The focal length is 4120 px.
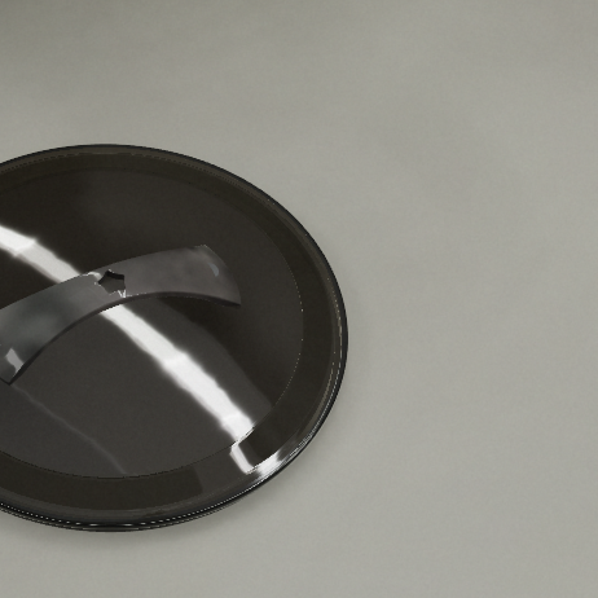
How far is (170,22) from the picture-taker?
1021mm

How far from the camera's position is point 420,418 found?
37.41 inches

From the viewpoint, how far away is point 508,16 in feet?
3.37

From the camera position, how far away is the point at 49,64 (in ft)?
3.31

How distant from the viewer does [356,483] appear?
0.94 metres

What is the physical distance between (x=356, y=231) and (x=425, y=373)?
4.5cm

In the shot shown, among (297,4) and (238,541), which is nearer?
(238,541)

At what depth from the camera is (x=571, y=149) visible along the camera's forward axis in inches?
39.47

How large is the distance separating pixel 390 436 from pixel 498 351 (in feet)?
0.12

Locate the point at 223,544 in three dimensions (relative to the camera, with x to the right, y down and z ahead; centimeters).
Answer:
(-1.7, 5.5, 92.6)

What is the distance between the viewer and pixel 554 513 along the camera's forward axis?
936 mm

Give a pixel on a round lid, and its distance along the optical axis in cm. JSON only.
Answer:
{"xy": [181, 321], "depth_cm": 94.9}

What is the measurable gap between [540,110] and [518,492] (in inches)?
4.52

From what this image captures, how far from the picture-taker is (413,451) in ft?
3.10

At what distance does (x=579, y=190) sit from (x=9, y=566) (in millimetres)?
175

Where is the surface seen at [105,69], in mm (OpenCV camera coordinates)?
(-47, -56, 1010)
